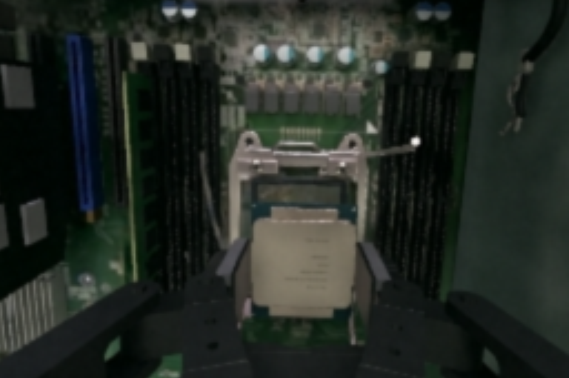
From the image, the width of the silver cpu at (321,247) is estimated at 4 centimetres.
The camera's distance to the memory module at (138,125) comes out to 17 centimetres.
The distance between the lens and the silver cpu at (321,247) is 15 centimetres.
